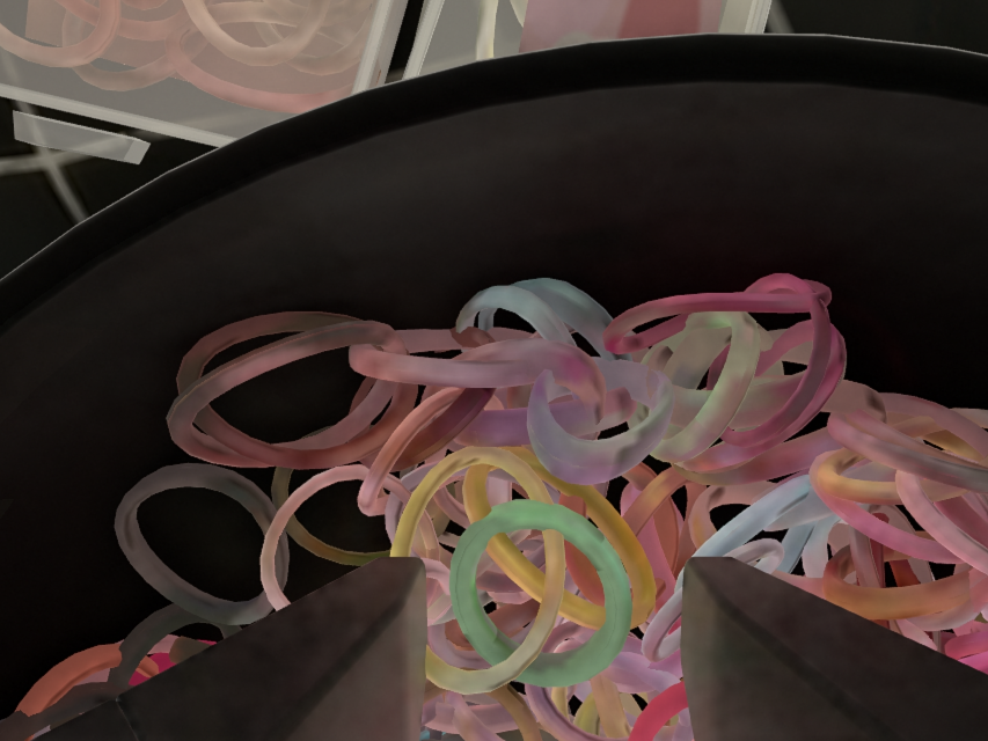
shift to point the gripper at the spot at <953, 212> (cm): right: 4 and up: 4
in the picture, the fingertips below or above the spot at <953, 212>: below
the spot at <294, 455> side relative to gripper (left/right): left
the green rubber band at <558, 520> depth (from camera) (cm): 10
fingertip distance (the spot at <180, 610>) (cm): 5
